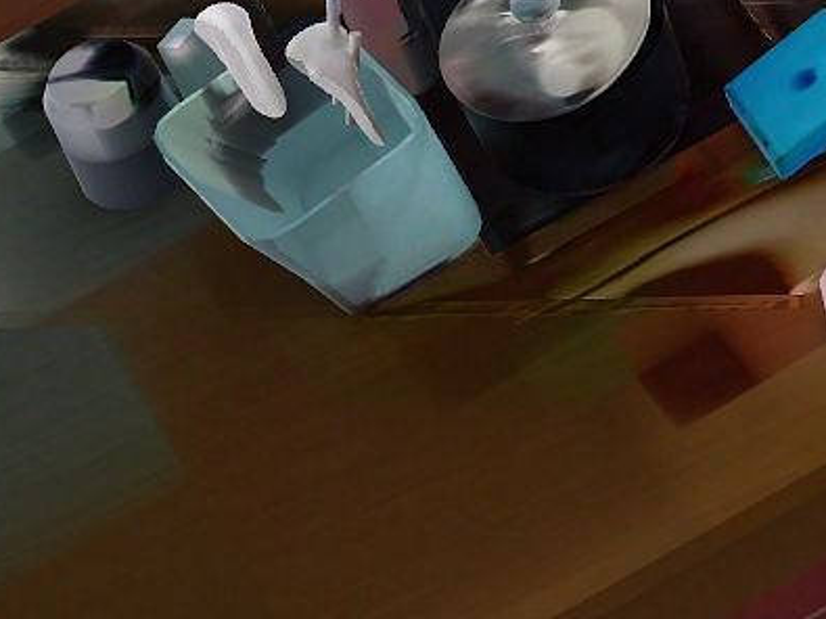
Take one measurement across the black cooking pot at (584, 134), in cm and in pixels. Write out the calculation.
Real span ≈ 15.2 cm
Edge pixels: (504, 173), (677, 41)
Span in the image = √((677 − 504)² + (173 − 41)²) = 218 px
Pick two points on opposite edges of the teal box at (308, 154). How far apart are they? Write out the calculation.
Real span ≈ 23.5 cm
Edge pixels: (203, 10), (407, 290)
Span in the image = √((407 − 203)² + (290 − 10)²) = 346 px
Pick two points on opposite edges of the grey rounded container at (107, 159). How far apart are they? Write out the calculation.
Real span ≈ 12.3 cm
Edge pixels: (82, 43), (156, 200)
Span in the image = √((156 − 82)² + (200 − 43)²) = 174 px
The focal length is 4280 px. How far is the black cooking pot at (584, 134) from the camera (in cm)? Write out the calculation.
Depth = focal length × real span / span in the image = 4280 × 15.2 / 218 = 298.4 cm
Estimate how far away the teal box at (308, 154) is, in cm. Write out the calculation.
Depth = focal length × real span / span in the image = 4280 × 23.5 / 346 = 290.7 cm
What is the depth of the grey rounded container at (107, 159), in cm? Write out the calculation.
Depth = focal length × real span / span in the image = 4280 × 12.3 / 174 = 302.6 cm
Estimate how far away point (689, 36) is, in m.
3.041
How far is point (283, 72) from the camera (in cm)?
296.5
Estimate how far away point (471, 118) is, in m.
2.945
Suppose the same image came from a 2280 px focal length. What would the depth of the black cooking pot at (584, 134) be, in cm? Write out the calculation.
Depth = focal length × real span / span in the image = 2280 × 15.2 / 218 = 159.0 cm
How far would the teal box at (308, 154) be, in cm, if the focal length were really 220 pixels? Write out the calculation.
Depth = focal length × real span / span in the image = 220 × 23.5 / 346 = 14.9 cm
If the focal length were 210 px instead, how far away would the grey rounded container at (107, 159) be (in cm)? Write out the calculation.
Depth = focal length × real span / span in the image = 210 × 12.3 / 174 = 14.8 cm
